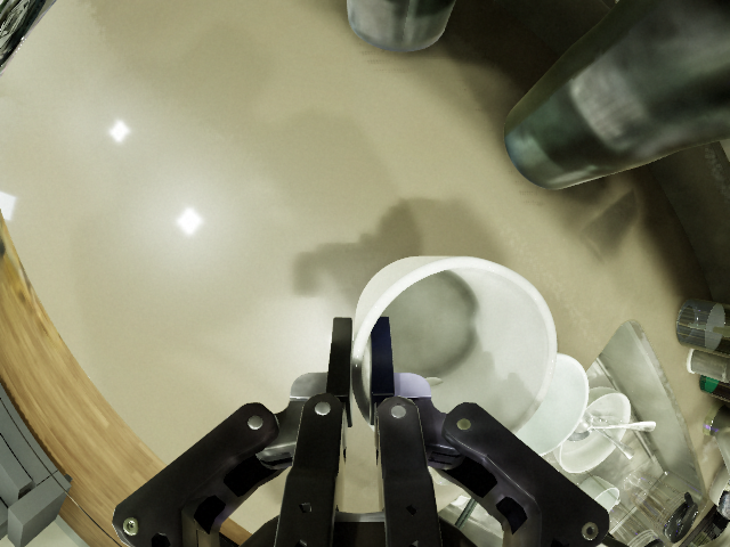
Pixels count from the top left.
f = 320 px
- Which sits further from the lens, the surface at (276, 51) or the surface at (504, 432)?
= surface at (276, 51)
- Tell me if the surface at (208, 343) is beyond 10 cm from the camera. True or false?
= True
- Guess how far the surface at (459, 111) is from the lens. [cm]
= 25.9
- Need depth of the surface at (155, 472) from the camera. [cm]
= 121.6
- What distance separates the surface at (282, 80) from the camera? [cm]
= 25.6
- Could you estimate how far the surface at (343, 266) is from the camera? [cm]
= 26.4
- I'm wondering how far the surface at (276, 51) is from the surface at (504, 432). [cm]
= 33.7
- What's the 3D distance the surface at (208, 343) to the surface at (459, 111)? [cm]
= 30.9
